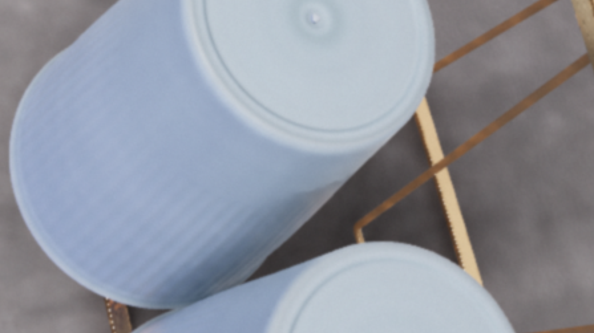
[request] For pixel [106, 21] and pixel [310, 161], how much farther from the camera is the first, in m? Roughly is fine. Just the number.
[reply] 0.04
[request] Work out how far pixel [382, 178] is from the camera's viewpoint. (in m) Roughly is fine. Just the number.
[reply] 0.40
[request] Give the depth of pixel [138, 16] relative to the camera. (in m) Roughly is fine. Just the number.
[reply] 0.24
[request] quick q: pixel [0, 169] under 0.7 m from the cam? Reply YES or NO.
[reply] YES
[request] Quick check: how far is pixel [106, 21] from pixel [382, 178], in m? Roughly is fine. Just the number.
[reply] 0.16
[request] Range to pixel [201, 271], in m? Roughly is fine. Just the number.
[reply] 0.29
